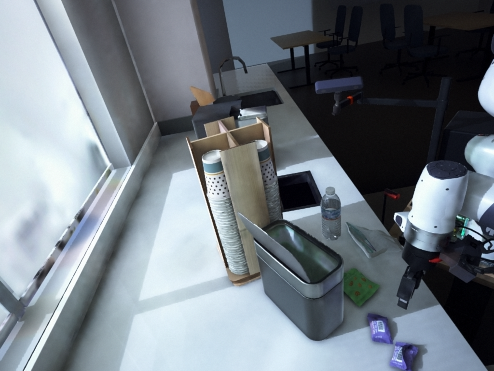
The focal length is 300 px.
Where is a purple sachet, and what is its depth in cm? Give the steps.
Location: (402, 361)
Edge pixels: (400, 368), (407, 344)
Size in pixels = sqrt((407 - 400)**2 + (368 - 344)**2) = 25 px
True size ~ 5.7 cm
Depth = focal length * true size / size in pixels = 300 * 5.7 / 25 = 68.4 cm
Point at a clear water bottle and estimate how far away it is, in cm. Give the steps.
Location: (331, 217)
Edge pixels: (321, 216), (341, 216)
Size in pixels = 341 - 321 = 20 px
True size ~ 6.4 cm
Depth = focal length * true size / size in pixels = 300 * 6.4 / 20 = 96.0 cm
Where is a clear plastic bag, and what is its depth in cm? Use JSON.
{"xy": [371, 247], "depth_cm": 96.0}
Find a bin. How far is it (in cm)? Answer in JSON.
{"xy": [295, 286], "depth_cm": 70.7}
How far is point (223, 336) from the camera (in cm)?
82.7
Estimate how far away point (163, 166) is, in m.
1.786
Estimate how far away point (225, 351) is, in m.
0.793
